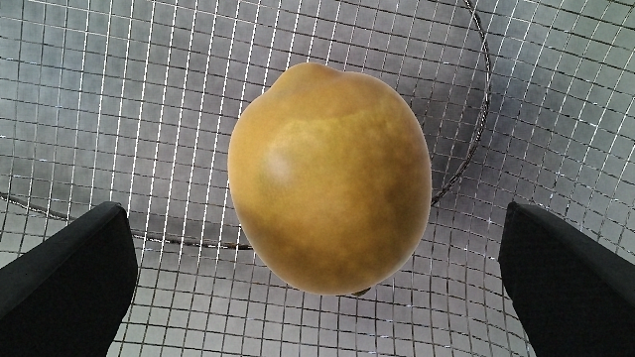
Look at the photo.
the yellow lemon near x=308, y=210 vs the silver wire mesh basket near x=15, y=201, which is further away The silver wire mesh basket
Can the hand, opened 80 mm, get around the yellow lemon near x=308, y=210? Yes
